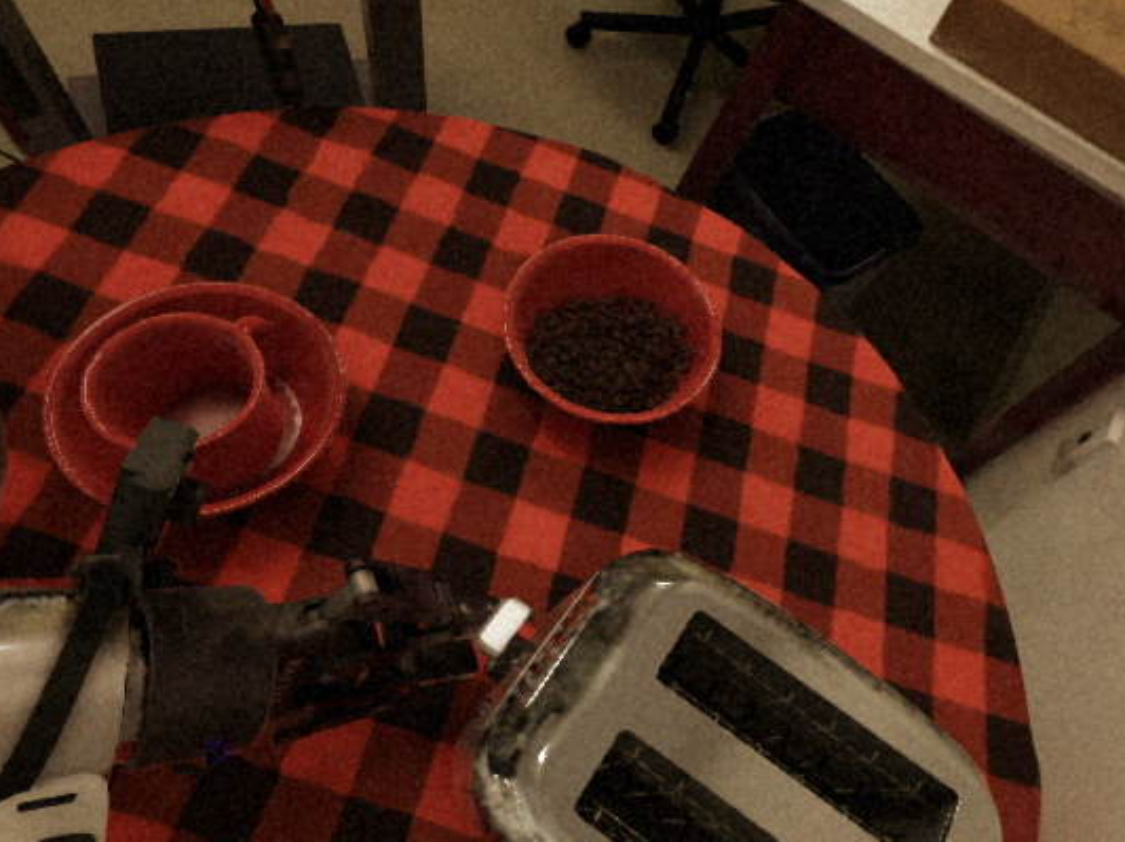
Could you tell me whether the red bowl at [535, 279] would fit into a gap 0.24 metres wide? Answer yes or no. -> yes
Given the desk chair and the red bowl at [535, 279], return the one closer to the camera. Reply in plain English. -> Comparing how far the desk chair and the red bowl at [535, 279] are from the camera, the nearer is the red bowl.
